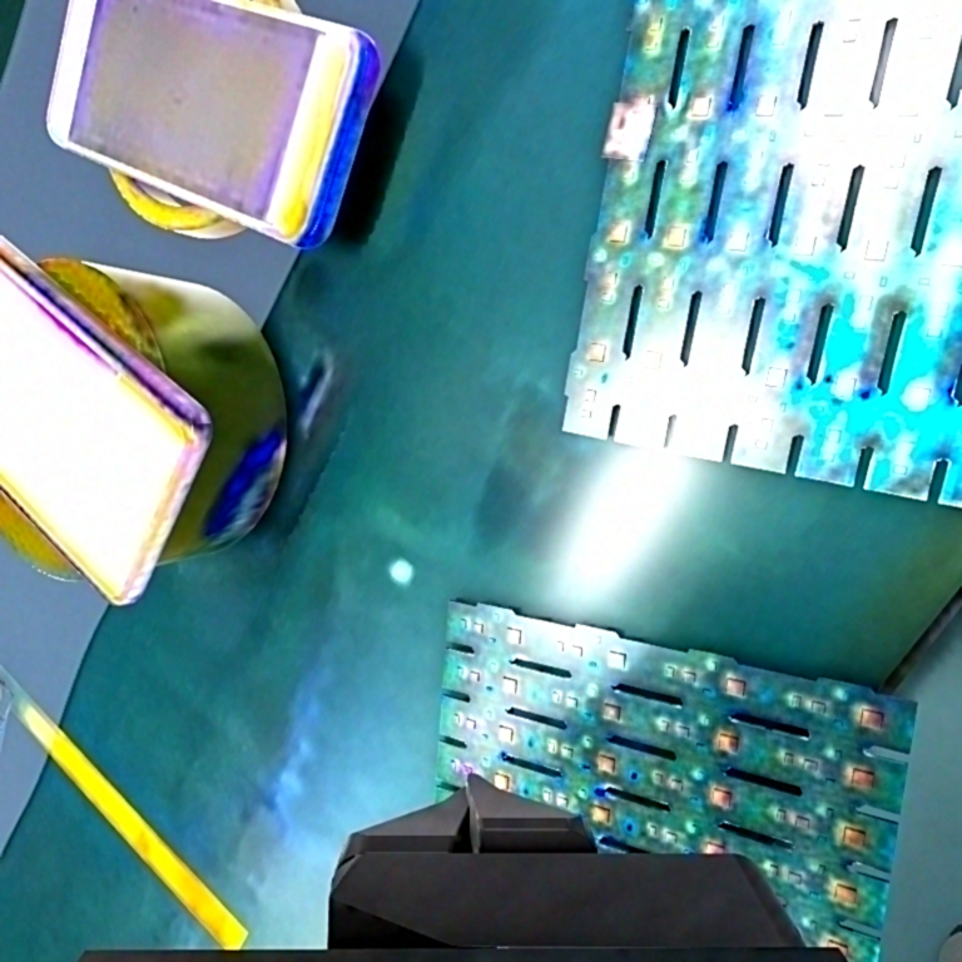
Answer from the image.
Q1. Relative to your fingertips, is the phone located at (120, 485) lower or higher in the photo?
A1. higher

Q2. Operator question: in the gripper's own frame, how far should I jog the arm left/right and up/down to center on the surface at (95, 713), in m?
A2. left: 0.176 metres and down: 0.034 metres

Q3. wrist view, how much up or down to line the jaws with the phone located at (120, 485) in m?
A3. up: 0.083 metres

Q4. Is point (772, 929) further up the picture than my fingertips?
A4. no

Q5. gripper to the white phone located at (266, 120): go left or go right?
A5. left

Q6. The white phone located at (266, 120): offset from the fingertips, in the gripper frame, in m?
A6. left: 0.067 metres, up: 0.199 metres and forward: 0.057 metres

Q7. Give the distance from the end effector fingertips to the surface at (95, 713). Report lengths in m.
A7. roughly 0.227 metres

